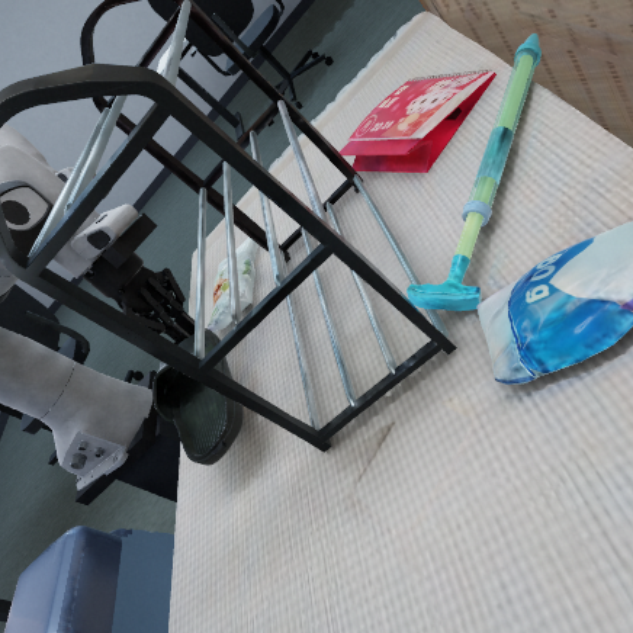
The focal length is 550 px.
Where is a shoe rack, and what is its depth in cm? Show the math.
Position in the image: (66, 293)
Edge pixels: (42, 75), (364, 409)
Span in the image = √((364 − 42)² + (409 − 75)²) = 464 px
Physical span ≈ 39.4 cm
Distance from the camera = focal length × physical span ÷ span in the image = 550 × 39.4 ÷ 464 = 46.7 cm
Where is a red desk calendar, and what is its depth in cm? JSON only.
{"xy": [443, 108], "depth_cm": 73.0}
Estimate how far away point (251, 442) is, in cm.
71.6
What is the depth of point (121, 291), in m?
0.77
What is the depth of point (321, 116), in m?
1.15
